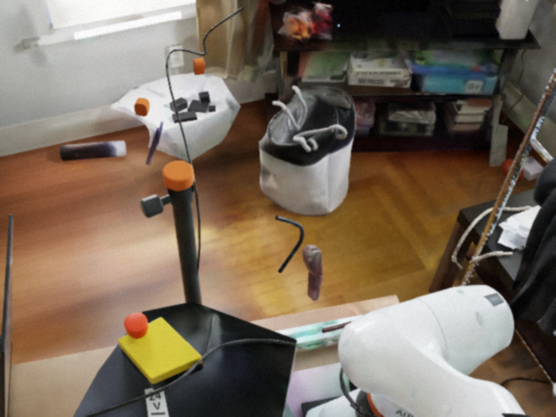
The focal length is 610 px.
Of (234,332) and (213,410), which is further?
(234,332)

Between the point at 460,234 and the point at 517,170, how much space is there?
1.356 feet

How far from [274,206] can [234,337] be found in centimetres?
143.8

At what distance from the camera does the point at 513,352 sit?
210.6 centimetres

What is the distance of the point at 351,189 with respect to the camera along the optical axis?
8.568 feet

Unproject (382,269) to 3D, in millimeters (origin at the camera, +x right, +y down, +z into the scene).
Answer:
(400, 234, 2328)

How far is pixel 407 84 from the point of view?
2.623m

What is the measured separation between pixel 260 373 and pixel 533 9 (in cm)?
194.3

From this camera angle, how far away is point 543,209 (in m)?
1.458

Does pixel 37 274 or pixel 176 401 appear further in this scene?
pixel 37 274

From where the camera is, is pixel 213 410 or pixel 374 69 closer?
pixel 213 410

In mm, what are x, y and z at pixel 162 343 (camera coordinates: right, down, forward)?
(-199, 232, 1048)

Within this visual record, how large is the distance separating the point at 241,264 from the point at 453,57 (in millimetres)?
1213

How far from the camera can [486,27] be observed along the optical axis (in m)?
2.463

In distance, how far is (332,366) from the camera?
3.913ft

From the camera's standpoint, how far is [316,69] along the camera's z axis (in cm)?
253.8

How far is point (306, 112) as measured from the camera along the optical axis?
2419mm
